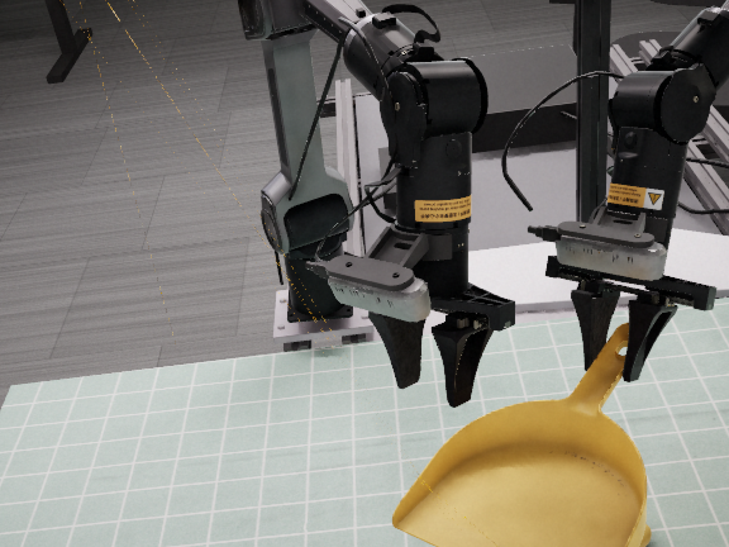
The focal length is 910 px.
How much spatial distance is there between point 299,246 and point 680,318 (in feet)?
1.494

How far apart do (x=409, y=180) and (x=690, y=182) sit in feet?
2.720

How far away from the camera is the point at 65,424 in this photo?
3.459 feet

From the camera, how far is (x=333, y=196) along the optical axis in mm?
1047

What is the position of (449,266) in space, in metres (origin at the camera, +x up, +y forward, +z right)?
(0.005, 0.686, 0.064)

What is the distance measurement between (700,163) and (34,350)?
5.980 feet

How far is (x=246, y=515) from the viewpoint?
0.906m

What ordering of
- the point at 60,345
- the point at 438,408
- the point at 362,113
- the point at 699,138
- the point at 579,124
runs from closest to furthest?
the point at 438,408
the point at 579,124
the point at 699,138
the point at 362,113
the point at 60,345

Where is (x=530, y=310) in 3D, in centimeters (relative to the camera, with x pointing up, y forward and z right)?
(-4.6, 112.7, 20.6)

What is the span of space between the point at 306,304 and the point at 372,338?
3.66 inches

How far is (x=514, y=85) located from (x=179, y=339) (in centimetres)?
125.1

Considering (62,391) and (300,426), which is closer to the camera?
(300,426)

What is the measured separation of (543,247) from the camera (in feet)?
3.998

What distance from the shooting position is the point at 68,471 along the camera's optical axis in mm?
990

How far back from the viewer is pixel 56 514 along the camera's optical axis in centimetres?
94.0

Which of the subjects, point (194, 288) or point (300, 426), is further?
point (194, 288)

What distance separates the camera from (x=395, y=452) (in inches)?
37.35

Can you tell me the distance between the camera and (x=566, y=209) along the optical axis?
134.5 cm

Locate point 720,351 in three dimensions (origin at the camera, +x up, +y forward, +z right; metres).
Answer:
(-0.087, 1.017, 0.399)

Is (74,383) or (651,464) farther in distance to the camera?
(74,383)

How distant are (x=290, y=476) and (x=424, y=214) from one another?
0.388m

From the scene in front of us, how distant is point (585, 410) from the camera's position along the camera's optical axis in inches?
29.94

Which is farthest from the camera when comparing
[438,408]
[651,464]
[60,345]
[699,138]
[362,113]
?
[60,345]
